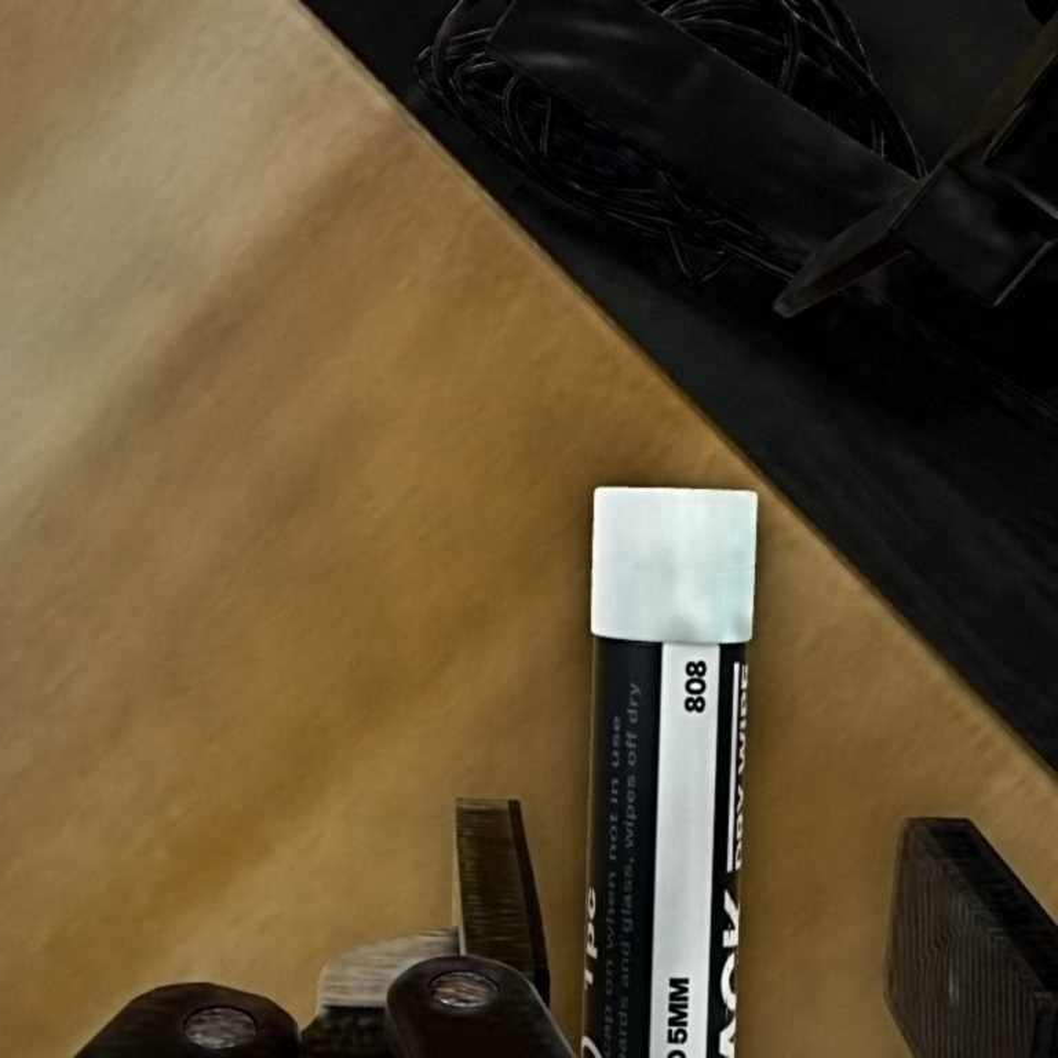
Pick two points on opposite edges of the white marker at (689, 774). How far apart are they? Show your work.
True span: about 1.7 cm
Edge pixels: (589, 771), (743, 776)
Span in pixels = sqrt((743 - 589)^2 + (776 - 771)^2) = 154 px
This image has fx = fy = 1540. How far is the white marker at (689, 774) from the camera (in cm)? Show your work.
Distance = focal length * true span / span in pixels = 1540 * 1.7 / 154 = 17.0 cm
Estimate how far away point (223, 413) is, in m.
0.19
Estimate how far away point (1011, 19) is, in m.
0.90
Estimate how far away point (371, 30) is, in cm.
92.3
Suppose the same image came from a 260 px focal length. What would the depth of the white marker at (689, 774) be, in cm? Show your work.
Distance = focal length * true span / span in pixels = 260 * 1.7 / 154 = 2.9 cm
